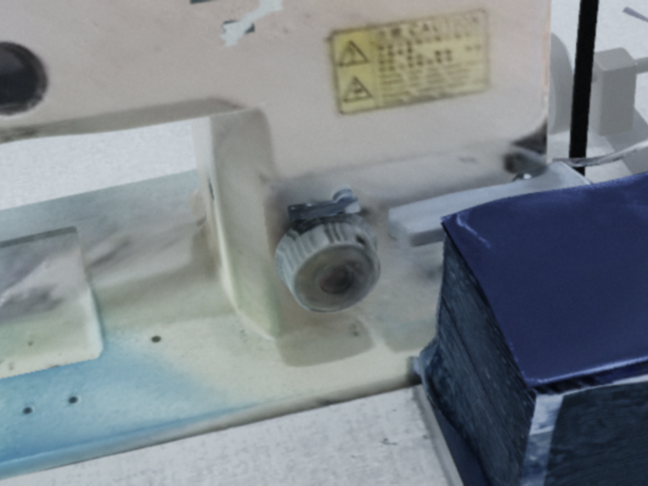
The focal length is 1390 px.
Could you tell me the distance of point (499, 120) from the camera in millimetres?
566

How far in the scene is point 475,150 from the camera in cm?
57.2

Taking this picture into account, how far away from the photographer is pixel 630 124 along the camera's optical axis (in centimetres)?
72.4

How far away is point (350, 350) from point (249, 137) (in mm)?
113

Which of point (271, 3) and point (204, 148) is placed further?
point (204, 148)

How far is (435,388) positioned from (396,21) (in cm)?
15.3

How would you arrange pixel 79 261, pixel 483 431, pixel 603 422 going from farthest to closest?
pixel 79 261
pixel 483 431
pixel 603 422

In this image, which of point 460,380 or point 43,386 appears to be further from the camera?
point 43,386

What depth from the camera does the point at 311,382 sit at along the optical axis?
0.596 metres

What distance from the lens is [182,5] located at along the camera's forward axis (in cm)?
50.6

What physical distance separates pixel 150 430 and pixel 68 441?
0.034 m

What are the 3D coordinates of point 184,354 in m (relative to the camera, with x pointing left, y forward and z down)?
(0.062, 0.616, 0.049)

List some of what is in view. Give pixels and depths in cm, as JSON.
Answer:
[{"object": "sewing machine dial", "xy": [331, 250], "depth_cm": 55.9}]

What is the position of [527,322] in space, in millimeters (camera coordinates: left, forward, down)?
(-72, 493, 28)

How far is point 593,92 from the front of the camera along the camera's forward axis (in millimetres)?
717

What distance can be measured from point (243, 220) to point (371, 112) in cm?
7.7

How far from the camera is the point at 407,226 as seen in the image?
0.558m

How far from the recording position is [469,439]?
1.783ft
